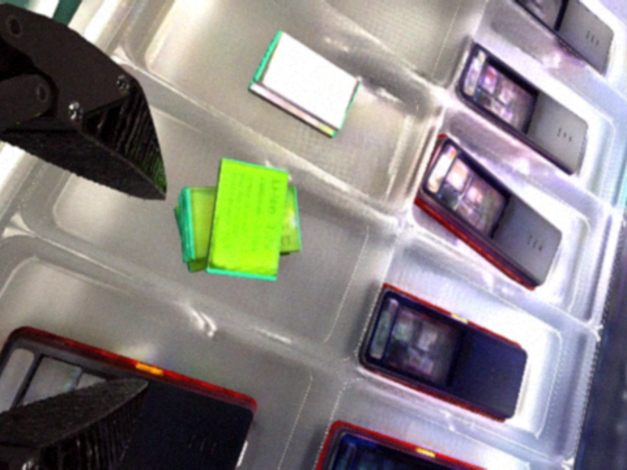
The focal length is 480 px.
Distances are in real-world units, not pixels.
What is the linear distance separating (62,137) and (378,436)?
9.16 inches

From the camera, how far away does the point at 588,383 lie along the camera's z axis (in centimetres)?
32.4

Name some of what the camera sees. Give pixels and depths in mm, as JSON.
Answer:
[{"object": "green battery", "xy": [260, 193], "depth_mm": 242}, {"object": "white battery", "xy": [329, 95], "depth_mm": 281}]

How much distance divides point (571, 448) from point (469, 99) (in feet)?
0.783

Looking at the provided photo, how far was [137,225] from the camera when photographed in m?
0.247

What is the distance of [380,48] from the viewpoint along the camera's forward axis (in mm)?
291

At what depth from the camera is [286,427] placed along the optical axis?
26.2 cm

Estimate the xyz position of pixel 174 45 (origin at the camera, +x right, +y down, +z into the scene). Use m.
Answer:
(-0.075, -0.102, 0.263)

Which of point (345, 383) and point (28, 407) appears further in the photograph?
point (345, 383)

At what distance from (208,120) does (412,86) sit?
5.30 inches

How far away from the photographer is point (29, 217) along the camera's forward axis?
0.712 ft

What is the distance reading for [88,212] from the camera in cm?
23.9

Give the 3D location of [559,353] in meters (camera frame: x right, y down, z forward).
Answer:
(0.176, 0.084, 0.341)

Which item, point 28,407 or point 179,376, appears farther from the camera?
point 179,376

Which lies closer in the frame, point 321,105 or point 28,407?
point 28,407

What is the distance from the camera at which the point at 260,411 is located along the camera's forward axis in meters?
0.258

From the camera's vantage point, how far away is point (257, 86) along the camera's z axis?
0.271 m

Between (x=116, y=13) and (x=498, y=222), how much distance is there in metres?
0.256
